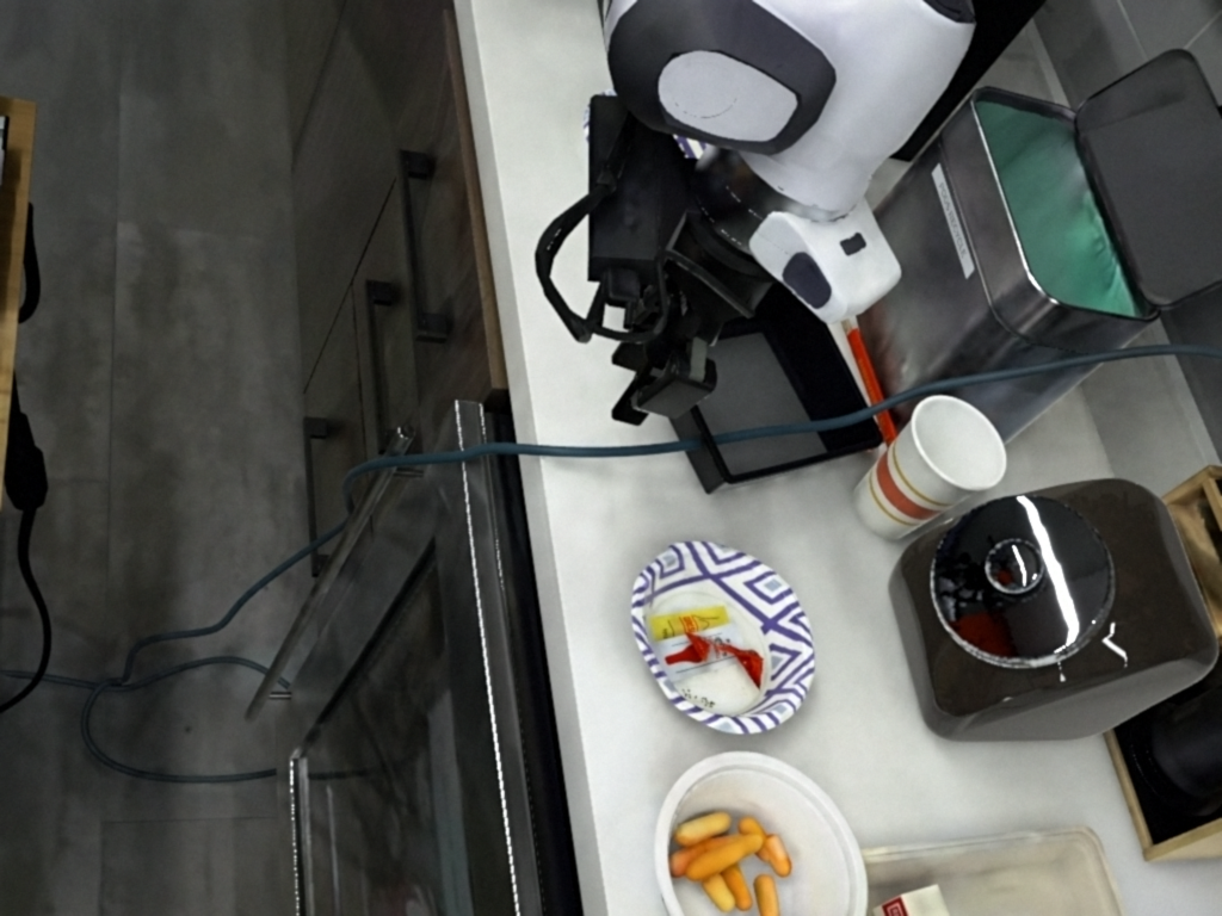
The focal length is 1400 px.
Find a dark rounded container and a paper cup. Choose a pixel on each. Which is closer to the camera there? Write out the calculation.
Dark rounded container: at (1040, 565), depth ≈ 97.3 cm
Paper cup: at (914, 466), depth ≈ 110.3 cm
Compare the depths: 97.3 < 110.3
Closer to the camera: dark rounded container
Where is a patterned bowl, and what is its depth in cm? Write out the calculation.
Location: (732, 687)
Edge pixels: (672, 544), (776, 726)
Size in pixels = √((776 - 672)² + (726 - 544)²) = 210 px
Real size ≈ 15.3 cm
Depth = focal length × real size / size in pixels = 1400 × 15.3 / 210 = 102.0 cm
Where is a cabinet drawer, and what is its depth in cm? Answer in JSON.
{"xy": [442, 179], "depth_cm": 132.6}
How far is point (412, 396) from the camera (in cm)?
144.1
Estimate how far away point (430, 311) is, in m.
1.329
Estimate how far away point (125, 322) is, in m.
1.988
